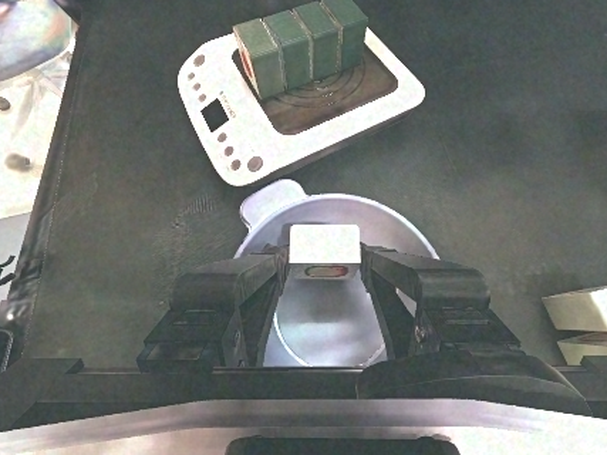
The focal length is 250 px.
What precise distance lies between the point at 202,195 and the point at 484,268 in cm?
23.0

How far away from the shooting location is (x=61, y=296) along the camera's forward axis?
0.195 m

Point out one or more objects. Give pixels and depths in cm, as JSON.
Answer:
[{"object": "green block", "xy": [253, 56], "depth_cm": 17.2}, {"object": "green sushi slice", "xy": [280, 31], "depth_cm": 17.7}, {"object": "white toy cooker", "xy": [347, 115], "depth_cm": 19.6}, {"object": "white block", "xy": [604, 302], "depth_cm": 13.2}]

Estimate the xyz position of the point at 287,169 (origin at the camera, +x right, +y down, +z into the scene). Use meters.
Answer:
(-0.011, -0.044, 0.196)

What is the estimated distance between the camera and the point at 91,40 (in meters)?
0.297

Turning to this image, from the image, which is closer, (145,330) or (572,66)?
(145,330)

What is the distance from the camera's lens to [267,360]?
147 millimetres

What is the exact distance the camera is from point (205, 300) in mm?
75

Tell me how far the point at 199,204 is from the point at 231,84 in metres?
0.103

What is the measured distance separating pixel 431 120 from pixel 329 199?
15.9 cm

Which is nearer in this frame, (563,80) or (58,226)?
(58,226)

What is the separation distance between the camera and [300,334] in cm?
16.7

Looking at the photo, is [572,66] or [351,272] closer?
[351,272]

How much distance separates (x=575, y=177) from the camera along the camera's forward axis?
7.91 inches

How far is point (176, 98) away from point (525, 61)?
0.363 m

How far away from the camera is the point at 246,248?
0.142 metres

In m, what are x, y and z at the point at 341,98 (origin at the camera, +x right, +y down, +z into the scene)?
(0.032, -0.104, 0.202)

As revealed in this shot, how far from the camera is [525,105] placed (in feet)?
0.757
